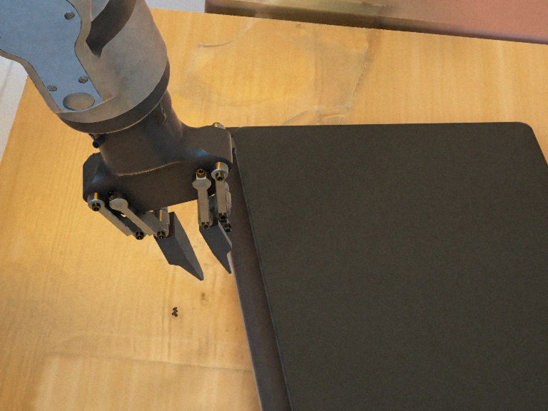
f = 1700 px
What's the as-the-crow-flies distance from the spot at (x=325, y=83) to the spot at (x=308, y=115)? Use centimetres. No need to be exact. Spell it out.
five centimetres
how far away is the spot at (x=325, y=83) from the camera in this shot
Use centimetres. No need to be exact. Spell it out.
one hundred thirty-four centimetres
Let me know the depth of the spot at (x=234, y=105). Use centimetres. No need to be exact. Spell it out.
one hundred thirty-one centimetres
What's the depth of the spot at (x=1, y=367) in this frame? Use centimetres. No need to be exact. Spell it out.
one hundred eight centimetres
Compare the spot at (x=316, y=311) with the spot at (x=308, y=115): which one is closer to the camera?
the spot at (x=316, y=311)
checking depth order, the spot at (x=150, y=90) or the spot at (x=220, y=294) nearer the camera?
the spot at (x=150, y=90)
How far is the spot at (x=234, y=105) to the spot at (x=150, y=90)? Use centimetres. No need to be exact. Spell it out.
thirty-nine centimetres
